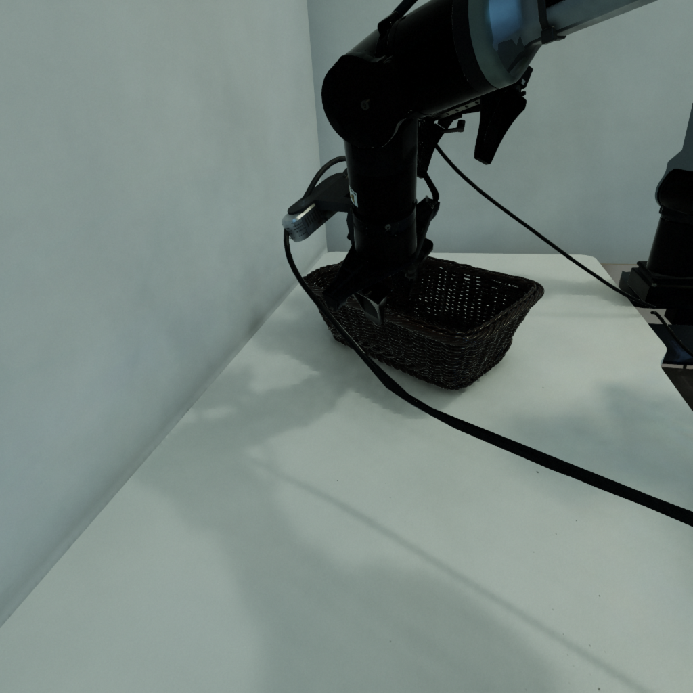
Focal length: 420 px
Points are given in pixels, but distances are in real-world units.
A straight line from the spot at pixel x=612, y=469 to the spot at pixel x=455, y=157 would be 746 millimetres long.
The spot at pixel x=630, y=53 and the spot at pixel x=390, y=27 sit about 796 millimetres from each other.
Going straight from the spot at pixel x=451, y=335 to the spot at pixel x=530, y=450 covers 182 millimetres.
The picture puts the spot at pixel x=630, y=53 at a depth of 769 millimetres.
